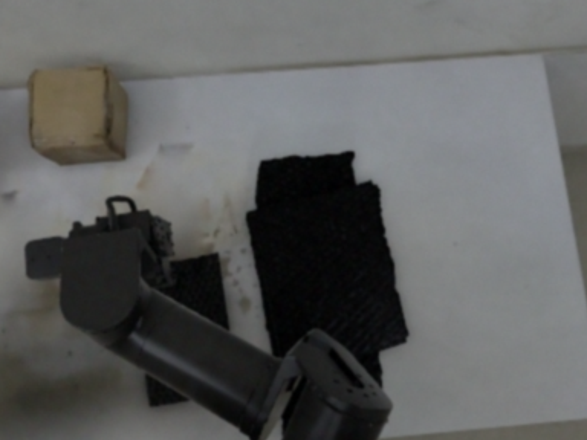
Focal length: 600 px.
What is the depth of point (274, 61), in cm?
100.8
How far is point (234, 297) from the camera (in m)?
0.946
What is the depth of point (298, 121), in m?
1.017
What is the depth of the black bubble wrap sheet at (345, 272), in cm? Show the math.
Physical span ≈ 20.6 cm
Edges: (266, 289), (394, 262)
Apparent span = √((394 - 266)² + (289 - 262)²) = 131 px
Distance = focal length × physical span / apparent span = 600 × 20.6 / 131 = 94.4 cm
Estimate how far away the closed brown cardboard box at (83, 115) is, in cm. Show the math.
Physical span ≈ 15.4 cm
Edges: (27, 119), (128, 112)
Apparent span = √((128 - 27)² + (119 - 112)²) = 101 px
Distance = focal length × physical span / apparent span = 600 × 15.4 / 101 = 91.5 cm
